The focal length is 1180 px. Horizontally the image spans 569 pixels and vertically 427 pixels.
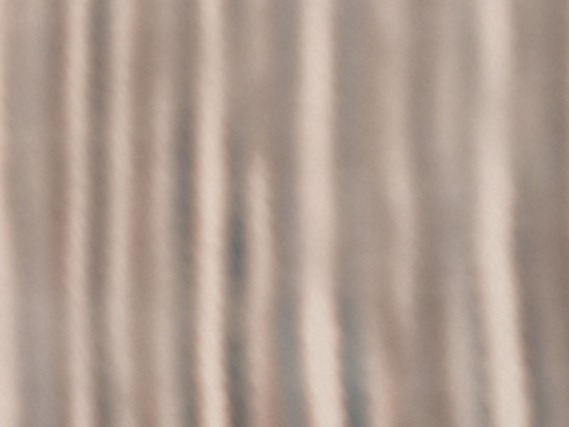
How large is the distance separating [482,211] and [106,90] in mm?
30

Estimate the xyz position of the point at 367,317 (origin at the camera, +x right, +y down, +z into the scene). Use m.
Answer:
(0.006, 0.008, 0.087)

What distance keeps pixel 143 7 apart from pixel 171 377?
0.094ft

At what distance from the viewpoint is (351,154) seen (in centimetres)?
9.0

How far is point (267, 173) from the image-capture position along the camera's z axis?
0.090m

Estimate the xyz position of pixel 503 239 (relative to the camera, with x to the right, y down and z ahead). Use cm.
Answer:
(1.6, 0.2, 8.8)

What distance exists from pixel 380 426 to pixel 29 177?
3.3cm

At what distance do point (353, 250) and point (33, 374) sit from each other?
2.6 centimetres

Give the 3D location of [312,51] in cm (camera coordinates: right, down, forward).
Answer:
(0.2, -1.2, 9.1)

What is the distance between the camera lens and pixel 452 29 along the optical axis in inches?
3.58

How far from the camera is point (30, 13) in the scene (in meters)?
0.093

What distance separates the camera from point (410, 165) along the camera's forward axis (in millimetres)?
89

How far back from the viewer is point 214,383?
88 millimetres

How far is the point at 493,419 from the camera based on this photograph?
86mm

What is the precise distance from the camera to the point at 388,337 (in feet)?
0.286

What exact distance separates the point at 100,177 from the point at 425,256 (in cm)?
2.6

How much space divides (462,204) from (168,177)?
22 millimetres

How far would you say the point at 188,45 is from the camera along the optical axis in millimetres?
92
